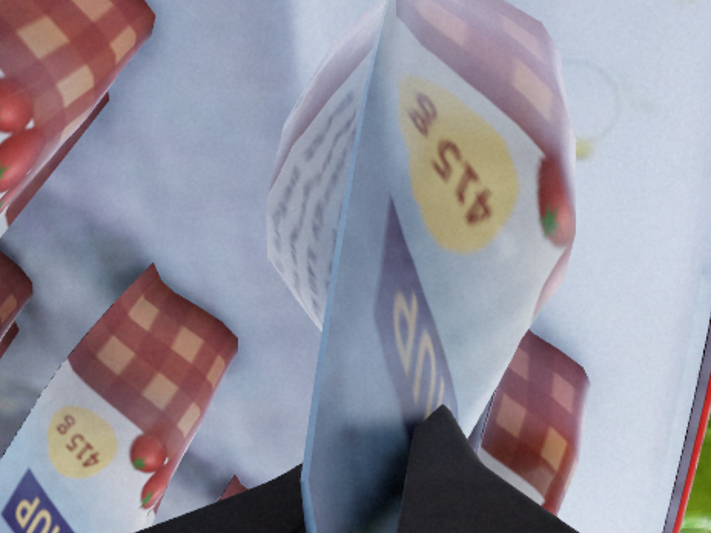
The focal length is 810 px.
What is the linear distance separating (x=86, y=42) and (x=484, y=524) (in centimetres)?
25.2

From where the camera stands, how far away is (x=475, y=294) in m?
0.129

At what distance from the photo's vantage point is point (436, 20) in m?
0.155

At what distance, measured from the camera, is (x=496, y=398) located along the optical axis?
0.954ft

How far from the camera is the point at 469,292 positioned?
0.419 feet

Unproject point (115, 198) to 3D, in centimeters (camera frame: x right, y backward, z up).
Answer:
(-11.3, -37.2, 3.0)

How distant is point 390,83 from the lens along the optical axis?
0.372ft

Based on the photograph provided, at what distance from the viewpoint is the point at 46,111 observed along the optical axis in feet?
0.835

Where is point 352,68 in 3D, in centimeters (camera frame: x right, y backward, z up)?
(-0.1, -14.7, 3.6)

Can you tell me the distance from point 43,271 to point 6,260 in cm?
2.5

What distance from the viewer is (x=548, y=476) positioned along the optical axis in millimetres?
288

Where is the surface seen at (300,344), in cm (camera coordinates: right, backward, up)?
(-2.7, -38.9, -3.7)

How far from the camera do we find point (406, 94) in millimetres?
121

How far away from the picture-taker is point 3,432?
57.5 cm
